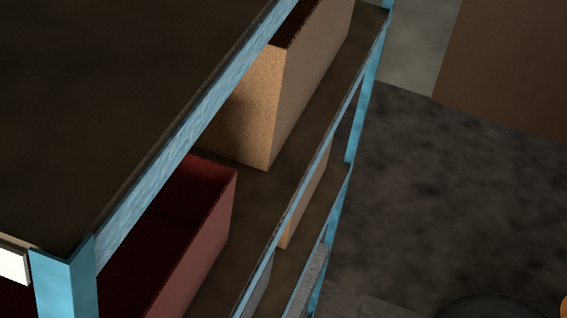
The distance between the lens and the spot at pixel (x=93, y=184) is 1.6 ft.
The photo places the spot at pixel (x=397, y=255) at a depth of 9.6 ft.
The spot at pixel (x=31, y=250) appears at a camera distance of 1.4 ft.
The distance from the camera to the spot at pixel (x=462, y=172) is 10.9 ft.
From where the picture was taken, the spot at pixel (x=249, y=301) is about 4.8 ft away.
